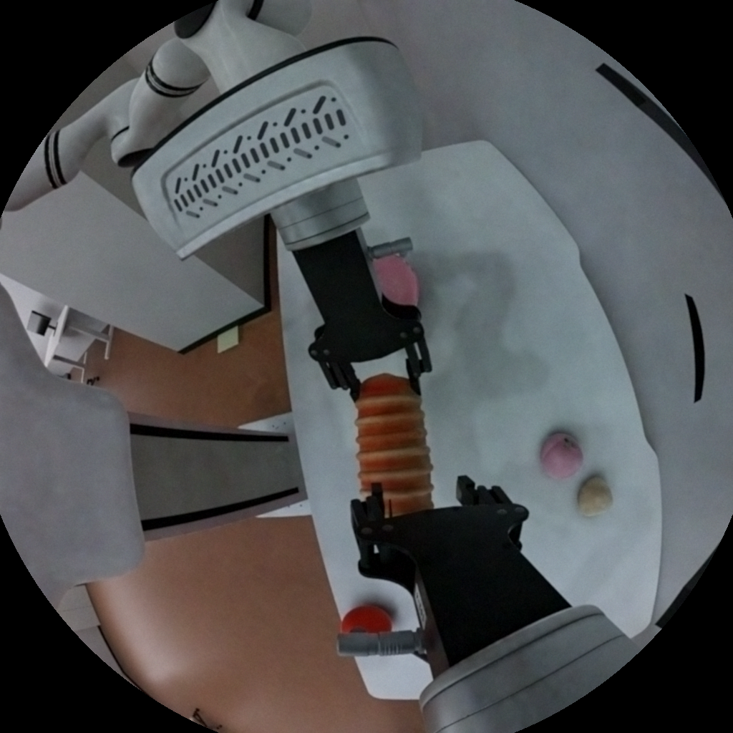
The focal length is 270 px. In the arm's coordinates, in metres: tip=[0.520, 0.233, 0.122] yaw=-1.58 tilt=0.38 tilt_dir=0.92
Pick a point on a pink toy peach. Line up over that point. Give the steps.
Pink toy peach: pixel (555, 457)
Spot straight below the gripper: (424, 486)
Offset right in the image: about 0.166 m
Offset up in the image: about -0.006 m, after correcting for the viewing angle (in raw pixels, the point is above the landing spot)
Image right, in the arm's axes = (cos(yaw), sin(yaw)) = (cos(-1.58), sin(-1.58)) = (-0.009, -1.000)
Image up, in the arm's axes = (-sin(yaw), cos(yaw)) = (1.000, -0.009)
Move = offset right * image right + offset up * image up = 0.166 * (-0.009, -1.000) + (-0.006) * (1.000, -0.009) = (-0.007, -0.166) m
Target = tip + move = (0.520, 0.233) + (-0.007, -0.166) = (0.513, 0.067) m
Distance to move = sqrt((-0.007)^2 + (-0.166)^2) = 0.166 m
Lined up before the move (within 0.02 m)? 0.166 >= 0.02, so no
